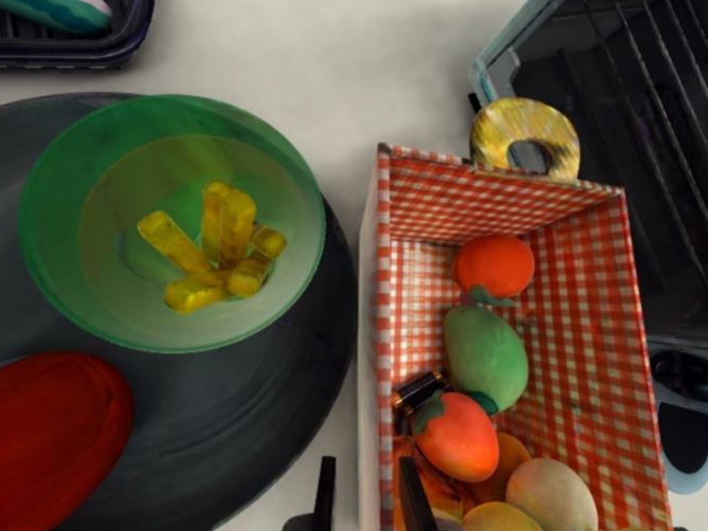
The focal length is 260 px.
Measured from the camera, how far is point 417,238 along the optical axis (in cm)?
22.3

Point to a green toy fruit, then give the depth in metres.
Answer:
(485, 364), 0.184 metres

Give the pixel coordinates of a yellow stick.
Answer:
[269, 240]

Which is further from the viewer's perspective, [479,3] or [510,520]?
[479,3]

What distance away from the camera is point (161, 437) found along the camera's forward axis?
158 mm

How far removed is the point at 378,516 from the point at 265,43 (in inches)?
12.67

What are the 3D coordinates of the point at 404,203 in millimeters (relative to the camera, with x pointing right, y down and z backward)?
(33, -41, -167)

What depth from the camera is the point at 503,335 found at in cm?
18.7

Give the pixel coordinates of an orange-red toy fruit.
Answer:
(474, 263)

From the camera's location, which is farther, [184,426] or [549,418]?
[549,418]

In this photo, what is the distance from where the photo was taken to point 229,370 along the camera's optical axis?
17.3 cm

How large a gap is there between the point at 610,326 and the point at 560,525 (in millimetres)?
120

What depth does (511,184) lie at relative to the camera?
155mm

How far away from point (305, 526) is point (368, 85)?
0.307 meters

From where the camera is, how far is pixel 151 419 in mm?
157

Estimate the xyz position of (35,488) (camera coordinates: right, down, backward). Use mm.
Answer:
(-118, 82, -93)

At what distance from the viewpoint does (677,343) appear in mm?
185

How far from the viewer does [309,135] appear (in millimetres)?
216

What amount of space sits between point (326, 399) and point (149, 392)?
111 millimetres

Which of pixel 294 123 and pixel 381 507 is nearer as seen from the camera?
pixel 381 507
